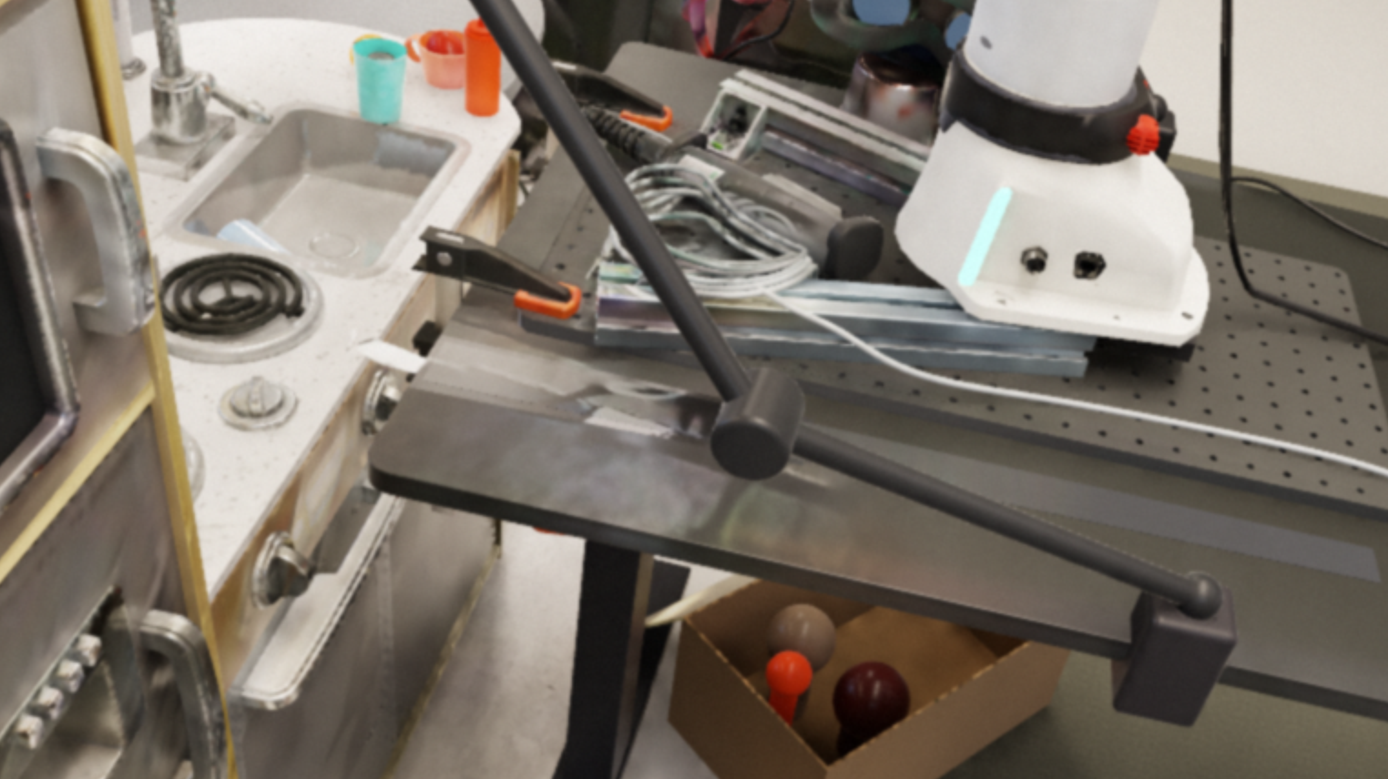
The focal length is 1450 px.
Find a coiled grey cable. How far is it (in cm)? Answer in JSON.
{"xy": [791, 264], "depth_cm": 95.0}
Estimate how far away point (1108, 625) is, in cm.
83.6
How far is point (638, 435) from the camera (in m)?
0.883
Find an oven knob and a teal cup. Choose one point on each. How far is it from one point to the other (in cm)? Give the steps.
Oven knob: pixel (281, 572), depth ≈ 99.3 cm
Teal cup: pixel (374, 86), depth ≈ 133.1 cm
Offset in the image plane ≈ 41.5 cm
Depth offset = 133.1 - 99.3 = 33.8 cm
Total distance = √(offset in the image plane² + depth offset²) = √(41.5² + 33.8²) = 53.5 cm
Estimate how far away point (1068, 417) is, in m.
0.960
